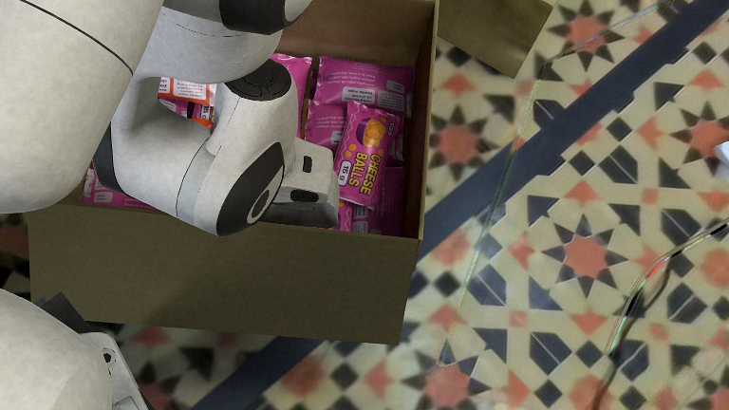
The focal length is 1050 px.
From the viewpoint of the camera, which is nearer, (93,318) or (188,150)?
(188,150)

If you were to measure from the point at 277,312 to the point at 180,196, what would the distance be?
0.839 feet

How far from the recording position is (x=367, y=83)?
4.577 ft

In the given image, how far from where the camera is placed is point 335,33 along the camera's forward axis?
53.71 inches

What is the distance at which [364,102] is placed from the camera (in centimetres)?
139.7

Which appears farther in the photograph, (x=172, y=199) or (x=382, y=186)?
(x=382, y=186)

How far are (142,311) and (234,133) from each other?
0.308 m

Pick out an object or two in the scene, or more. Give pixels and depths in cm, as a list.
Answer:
- pink packet (362,163): 133.5 cm

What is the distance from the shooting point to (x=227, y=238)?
1161mm

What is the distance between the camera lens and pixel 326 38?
4.528 ft

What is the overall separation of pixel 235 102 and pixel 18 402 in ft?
1.781

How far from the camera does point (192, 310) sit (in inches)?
47.80

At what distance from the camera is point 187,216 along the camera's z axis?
3.369 ft

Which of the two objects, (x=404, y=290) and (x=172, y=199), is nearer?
(x=172, y=199)

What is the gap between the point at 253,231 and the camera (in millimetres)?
1155

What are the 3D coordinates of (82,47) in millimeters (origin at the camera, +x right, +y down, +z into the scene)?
(-149, -83, 553)

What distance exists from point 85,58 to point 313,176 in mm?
606

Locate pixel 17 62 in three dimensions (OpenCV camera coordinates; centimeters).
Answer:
(-17.8, -7.3, 53.7)
